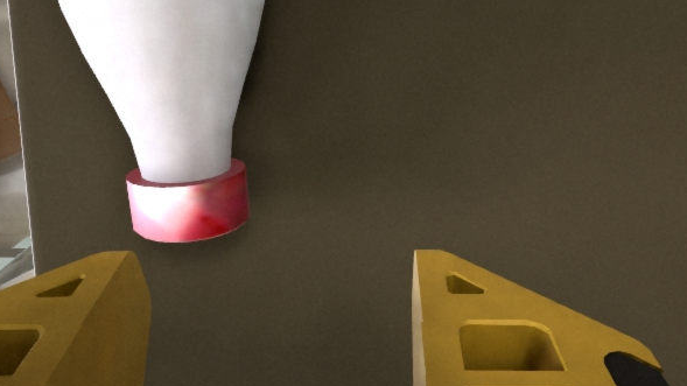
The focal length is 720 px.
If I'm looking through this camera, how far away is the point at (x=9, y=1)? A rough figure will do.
The point at (x=9, y=1) sits about 18 cm away.

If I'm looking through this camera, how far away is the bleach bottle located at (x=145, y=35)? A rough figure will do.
The bleach bottle located at (x=145, y=35) sits about 14 cm away.

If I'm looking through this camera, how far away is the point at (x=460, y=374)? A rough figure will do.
The point at (x=460, y=374) sits about 8 cm away.

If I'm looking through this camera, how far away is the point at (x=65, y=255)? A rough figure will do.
The point at (x=65, y=255) sits about 19 cm away.

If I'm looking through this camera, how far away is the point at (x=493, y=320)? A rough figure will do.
The point at (x=493, y=320) sits about 9 cm away.

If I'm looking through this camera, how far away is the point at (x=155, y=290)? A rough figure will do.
The point at (x=155, y=290) sits about 20 cm away.

